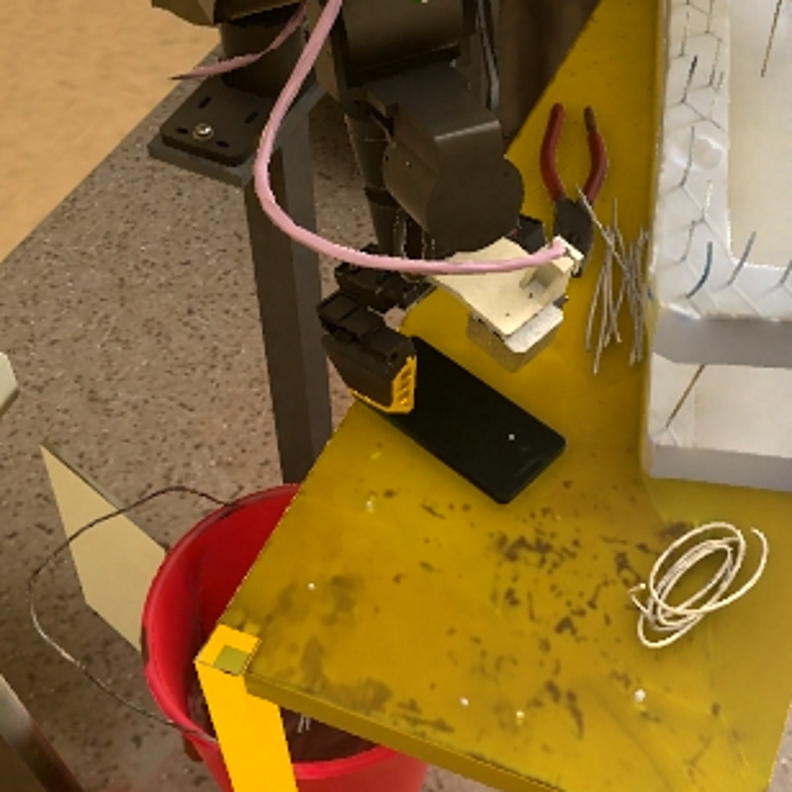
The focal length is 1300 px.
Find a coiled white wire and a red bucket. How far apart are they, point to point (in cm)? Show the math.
Coiled white wire: at (646, 610), depth ≈ 77.6 cm
Red bucket: at (217, 554), depth ≈ 115.1 cm
Difference in the image plane ≈ 31.7 cm
Depth difference = 115.1 − 77.6 = 37.5 cm
Distance = √(difference in the image plane² + depth difference²) = √(31.7² + 37.5²) = 49.1 cm
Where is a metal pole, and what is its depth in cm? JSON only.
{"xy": [37, 757], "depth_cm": 103.3}
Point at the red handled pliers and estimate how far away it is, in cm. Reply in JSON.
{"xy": [564, 227], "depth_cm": 100.5}
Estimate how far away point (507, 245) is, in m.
0.766
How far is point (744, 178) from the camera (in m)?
1.008
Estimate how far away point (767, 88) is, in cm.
108.4
